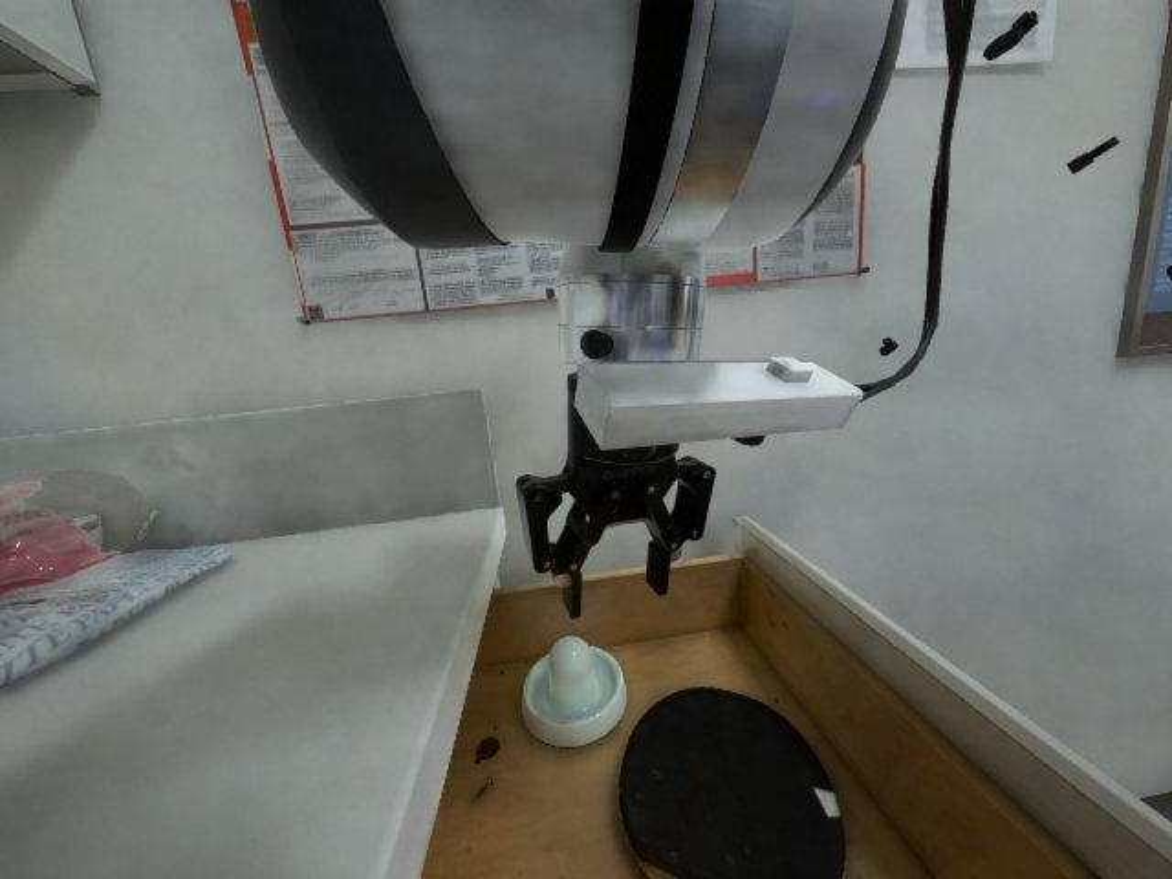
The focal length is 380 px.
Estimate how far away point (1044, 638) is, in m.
0.619
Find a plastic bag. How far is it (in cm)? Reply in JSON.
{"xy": [43, 522], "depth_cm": 28.7}
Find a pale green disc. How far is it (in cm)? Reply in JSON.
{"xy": [583, 704], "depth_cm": 36.4}
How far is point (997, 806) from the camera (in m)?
0.193
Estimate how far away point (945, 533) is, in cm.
56.4
